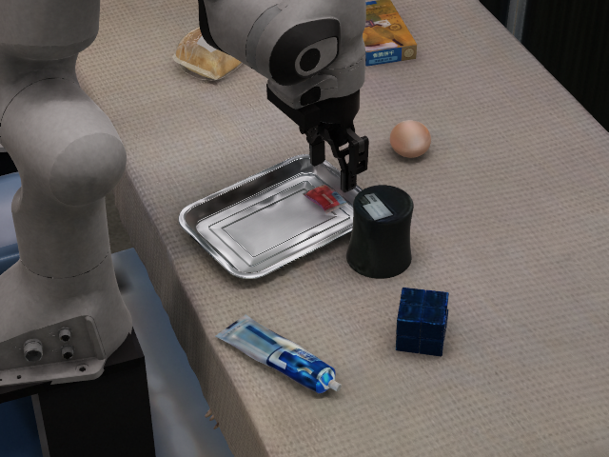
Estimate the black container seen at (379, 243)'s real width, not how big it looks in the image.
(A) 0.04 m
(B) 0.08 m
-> (B)
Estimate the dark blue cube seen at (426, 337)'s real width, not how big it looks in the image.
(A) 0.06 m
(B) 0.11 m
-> (A)
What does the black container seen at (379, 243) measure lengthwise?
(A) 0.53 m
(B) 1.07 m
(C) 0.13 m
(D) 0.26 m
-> (C)
